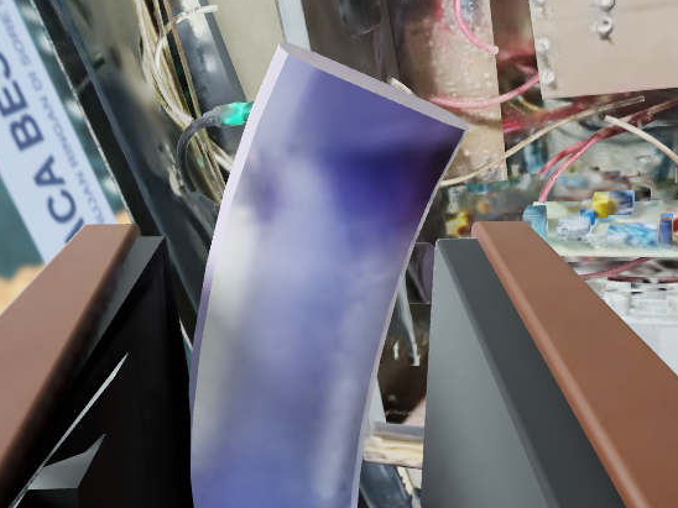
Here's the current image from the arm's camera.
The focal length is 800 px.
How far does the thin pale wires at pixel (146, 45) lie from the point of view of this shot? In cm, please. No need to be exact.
About 39 centimetres
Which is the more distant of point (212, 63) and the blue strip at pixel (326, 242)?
Point (212, 63)
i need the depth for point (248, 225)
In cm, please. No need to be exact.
About 6 centimetres
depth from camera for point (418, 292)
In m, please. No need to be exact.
About 0.41 metres
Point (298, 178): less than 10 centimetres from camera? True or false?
True
